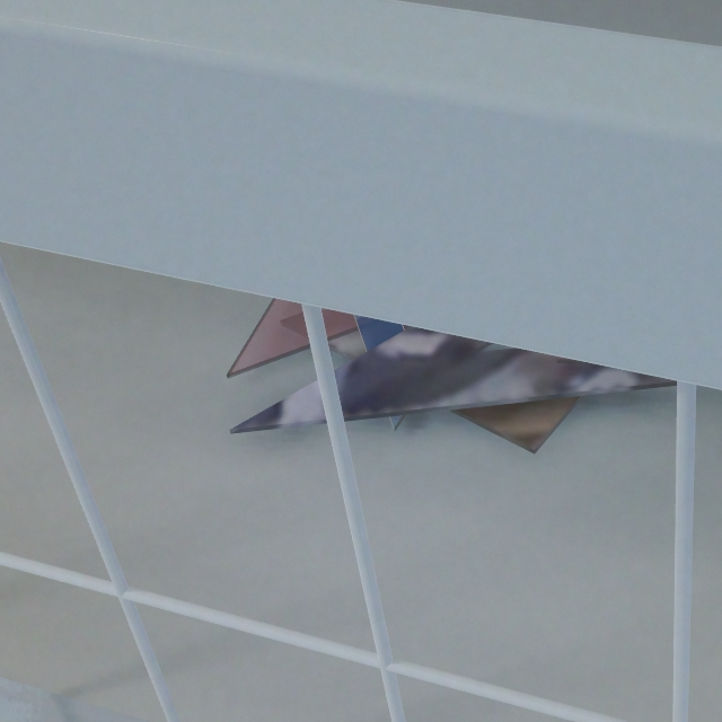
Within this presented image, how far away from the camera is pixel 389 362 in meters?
0.434

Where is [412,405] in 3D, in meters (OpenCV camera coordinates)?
(0.012, 0.011, 0.425)

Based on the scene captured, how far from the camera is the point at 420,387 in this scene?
1.405 feet

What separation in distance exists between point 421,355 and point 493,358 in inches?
0.69

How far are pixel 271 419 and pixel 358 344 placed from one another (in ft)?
0.117

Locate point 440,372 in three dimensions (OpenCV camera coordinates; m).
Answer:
(0.019, 0.003, 0.431)

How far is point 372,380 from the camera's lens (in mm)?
431

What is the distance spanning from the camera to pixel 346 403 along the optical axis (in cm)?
42.7

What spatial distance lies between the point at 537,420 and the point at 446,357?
2.7 centimetres

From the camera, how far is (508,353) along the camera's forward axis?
0.433 metres

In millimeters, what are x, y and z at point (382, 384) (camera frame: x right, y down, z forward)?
(5, 6, 430)

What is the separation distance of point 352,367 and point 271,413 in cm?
2.3

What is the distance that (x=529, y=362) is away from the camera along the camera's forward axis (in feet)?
1.412

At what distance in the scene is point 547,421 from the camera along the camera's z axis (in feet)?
1.397

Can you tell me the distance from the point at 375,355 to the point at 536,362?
1.53 inches

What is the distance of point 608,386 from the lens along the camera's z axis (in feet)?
1.389

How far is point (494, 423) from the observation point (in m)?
0.427
